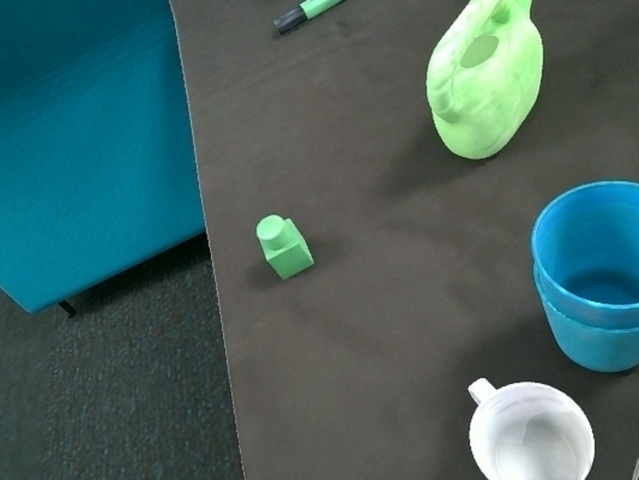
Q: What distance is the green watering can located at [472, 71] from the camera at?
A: 16.7 inches
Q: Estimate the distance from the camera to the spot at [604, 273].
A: 13.7 inches
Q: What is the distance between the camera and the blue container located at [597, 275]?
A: 13.8 inches
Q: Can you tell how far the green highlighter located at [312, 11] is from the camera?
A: 27.3 inches
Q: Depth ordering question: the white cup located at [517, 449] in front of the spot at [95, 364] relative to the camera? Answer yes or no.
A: yes
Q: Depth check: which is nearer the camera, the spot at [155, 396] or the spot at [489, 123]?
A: the spot at [489, 123]
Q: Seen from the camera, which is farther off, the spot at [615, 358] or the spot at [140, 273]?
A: the spot at [140, 273]
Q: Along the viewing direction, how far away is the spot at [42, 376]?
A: 51.5 inches
